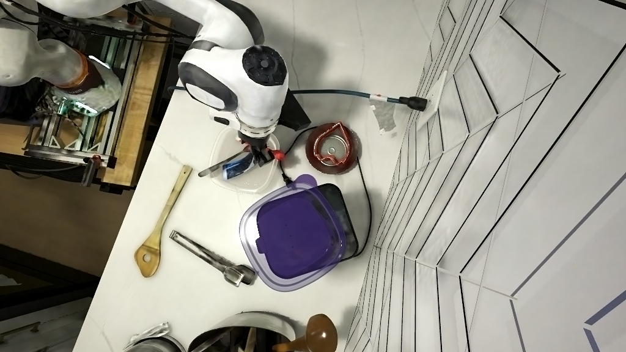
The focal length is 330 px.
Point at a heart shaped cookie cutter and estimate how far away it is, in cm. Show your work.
Pixel: (348, 154)
Endpoints: (317, 158), (349, 137)
Size in pixels = sqrt((349 - 317)^2 + (158 - 137)^2) = 38 px
True size: about 9.3 cm
Depth = focal length * true size / size in pixels = 330 * 9.3 / 38 = 80.8 cm
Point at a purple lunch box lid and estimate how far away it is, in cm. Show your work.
Pixel: (294, 244)
Endpoints: (267, 194), (317, 279)
Size in pixels = sqrt((317 - 267)^2 + (279 - 194)^2) = 99 px
True size: about 17.1 cm
Depth = focal length * true size / size in pixels = 330 * 17.1 / 99 = 57.0 cm
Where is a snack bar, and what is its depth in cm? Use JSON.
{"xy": [243, 168], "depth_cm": 86.0}
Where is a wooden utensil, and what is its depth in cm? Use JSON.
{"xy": [151, 269], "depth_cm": 84.3}
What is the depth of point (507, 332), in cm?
20.0
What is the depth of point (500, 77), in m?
0.332
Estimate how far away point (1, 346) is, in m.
1.055
